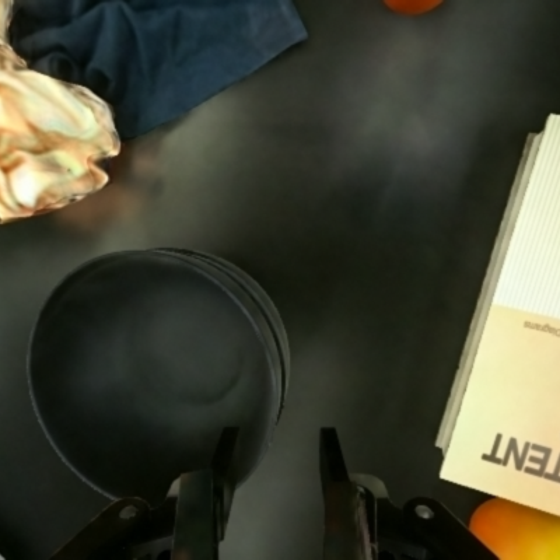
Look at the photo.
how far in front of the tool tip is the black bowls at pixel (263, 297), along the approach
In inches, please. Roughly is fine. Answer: 4 inches
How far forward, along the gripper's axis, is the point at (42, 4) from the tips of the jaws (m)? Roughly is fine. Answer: 0.16 meters
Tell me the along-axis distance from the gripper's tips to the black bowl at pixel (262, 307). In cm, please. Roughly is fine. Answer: 7 centimeters
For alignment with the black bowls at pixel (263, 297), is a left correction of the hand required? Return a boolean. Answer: true
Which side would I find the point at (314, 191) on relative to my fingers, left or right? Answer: right
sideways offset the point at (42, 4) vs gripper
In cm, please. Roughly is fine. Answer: left: 19 centimeters
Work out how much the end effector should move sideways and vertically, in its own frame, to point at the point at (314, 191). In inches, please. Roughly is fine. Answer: right: 1 inch, then up: 5 inches
